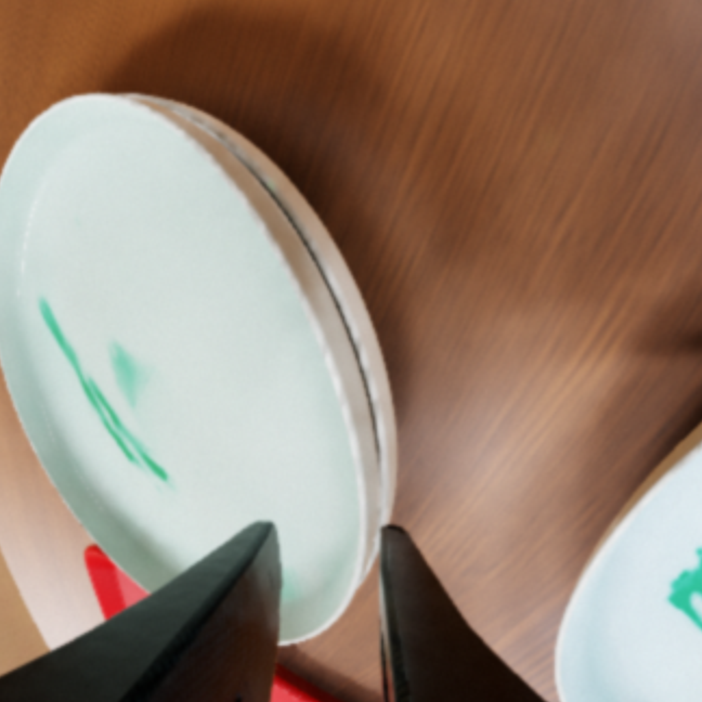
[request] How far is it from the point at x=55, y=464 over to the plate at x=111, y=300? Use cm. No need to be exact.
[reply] 10 centimeters
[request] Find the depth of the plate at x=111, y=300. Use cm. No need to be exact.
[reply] 15 centimeters
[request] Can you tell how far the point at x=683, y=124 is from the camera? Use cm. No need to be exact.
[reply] 7 centimeters
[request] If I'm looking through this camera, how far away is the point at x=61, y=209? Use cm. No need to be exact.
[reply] 15 centimeters
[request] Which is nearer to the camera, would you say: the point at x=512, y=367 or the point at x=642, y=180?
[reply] The point at x=642, y=180
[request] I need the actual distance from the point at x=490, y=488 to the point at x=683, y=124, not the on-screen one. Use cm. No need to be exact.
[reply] 10 centimeters
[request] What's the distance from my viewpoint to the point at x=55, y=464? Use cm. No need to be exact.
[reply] 20 centimeters
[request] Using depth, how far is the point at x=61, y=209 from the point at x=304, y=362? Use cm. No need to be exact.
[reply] 11 centimeters
